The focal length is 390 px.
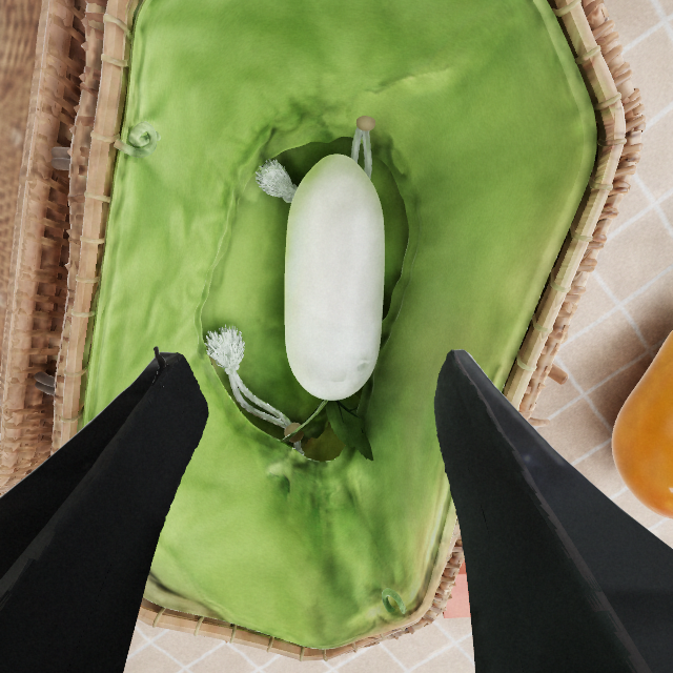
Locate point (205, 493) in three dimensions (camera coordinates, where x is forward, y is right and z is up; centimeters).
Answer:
(19.9, -6.7, -8.1)

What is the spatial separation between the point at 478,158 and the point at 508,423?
0.420ft

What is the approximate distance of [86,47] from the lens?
0.355 ft

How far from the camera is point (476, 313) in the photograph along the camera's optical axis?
0.147 meters

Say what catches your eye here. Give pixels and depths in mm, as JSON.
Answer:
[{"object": "white vegetable", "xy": [315, 262], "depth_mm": 181}]

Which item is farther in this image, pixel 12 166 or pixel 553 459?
pixel 12 166

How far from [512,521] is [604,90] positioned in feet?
0.370

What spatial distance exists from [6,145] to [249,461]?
0.196m

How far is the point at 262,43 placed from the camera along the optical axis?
0.151 m

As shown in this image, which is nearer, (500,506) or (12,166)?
(500,506)

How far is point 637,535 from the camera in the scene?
52mm

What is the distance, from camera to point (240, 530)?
19.1cm

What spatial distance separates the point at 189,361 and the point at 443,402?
0.162 meters

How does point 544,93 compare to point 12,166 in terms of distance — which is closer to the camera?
point 544,93

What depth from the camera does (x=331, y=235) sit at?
17.7 cm

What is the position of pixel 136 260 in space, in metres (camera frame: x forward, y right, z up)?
(0.139, -0.072, 0.027)

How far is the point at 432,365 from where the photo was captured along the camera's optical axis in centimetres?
17.8

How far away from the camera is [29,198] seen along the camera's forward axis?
0.433 feet
